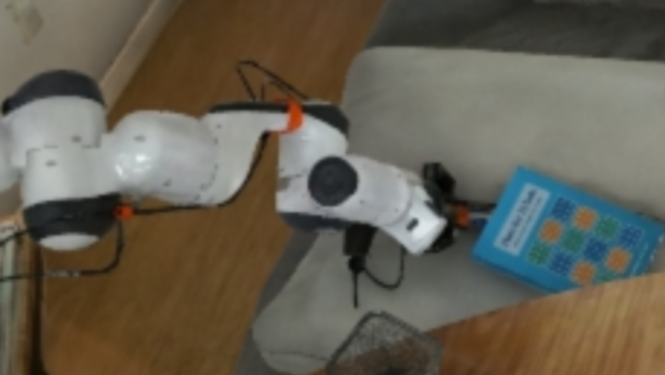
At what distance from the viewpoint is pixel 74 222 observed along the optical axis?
4.613ft

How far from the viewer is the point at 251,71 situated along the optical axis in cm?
331.2

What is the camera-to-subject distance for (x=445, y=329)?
141.9 centimetres

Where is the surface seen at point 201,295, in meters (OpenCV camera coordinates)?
(-0.303, 0.249, 2.832)

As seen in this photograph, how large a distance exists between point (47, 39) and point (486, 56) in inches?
55.44

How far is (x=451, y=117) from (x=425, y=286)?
284mm

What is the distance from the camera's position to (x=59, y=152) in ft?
4.649

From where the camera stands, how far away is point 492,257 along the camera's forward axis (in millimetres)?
1800

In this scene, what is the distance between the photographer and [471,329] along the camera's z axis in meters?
1.413

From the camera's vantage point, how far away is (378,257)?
1890 millimetres

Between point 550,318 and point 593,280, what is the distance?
1.236 ft

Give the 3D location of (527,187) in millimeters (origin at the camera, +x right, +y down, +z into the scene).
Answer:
(292, 0, 1839)

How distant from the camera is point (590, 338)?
4.527ft

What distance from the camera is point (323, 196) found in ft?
5.310

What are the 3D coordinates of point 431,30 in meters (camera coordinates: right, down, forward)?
(0.200, -0.318, 2.486)
